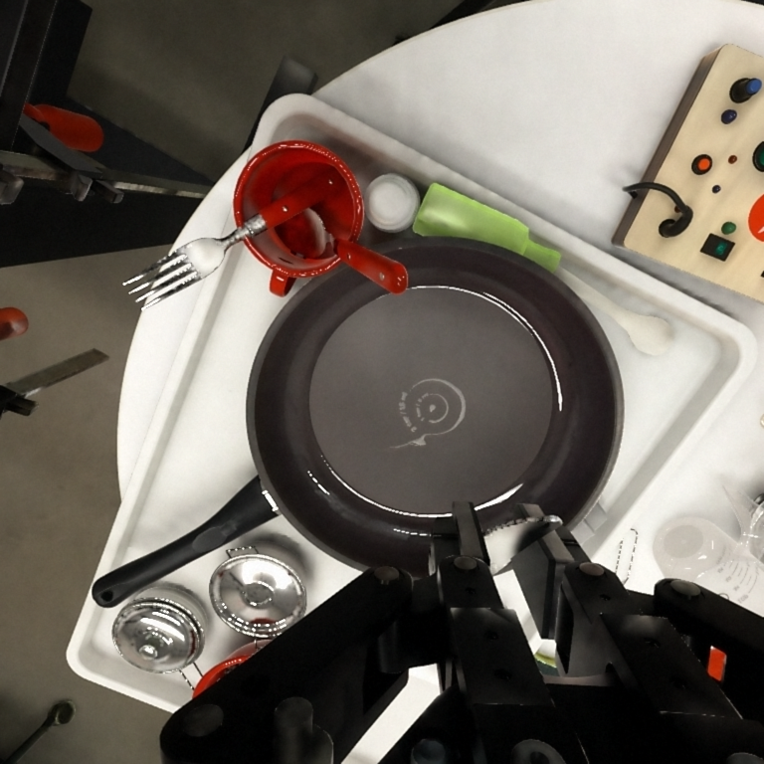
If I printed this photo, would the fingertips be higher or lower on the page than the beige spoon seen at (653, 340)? Lower.
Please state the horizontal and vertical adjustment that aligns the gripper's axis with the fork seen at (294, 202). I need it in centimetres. Left 10.9 cm; up 13.8 cm.
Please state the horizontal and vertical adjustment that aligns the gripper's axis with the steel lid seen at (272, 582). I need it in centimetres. Left 15.4 cm; down 21.2 cm.
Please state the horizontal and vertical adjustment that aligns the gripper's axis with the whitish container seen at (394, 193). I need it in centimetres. Left 3.3 cm; up 14.0 cm.
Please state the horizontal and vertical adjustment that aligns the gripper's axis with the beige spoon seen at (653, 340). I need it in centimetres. Right 19.2 cm; up 2.9 cm.
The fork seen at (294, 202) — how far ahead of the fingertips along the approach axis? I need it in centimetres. 25.3 cm.
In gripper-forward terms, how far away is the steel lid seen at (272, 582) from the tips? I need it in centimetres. 30.9 cm.
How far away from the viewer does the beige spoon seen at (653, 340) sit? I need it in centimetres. 45.2 cm.
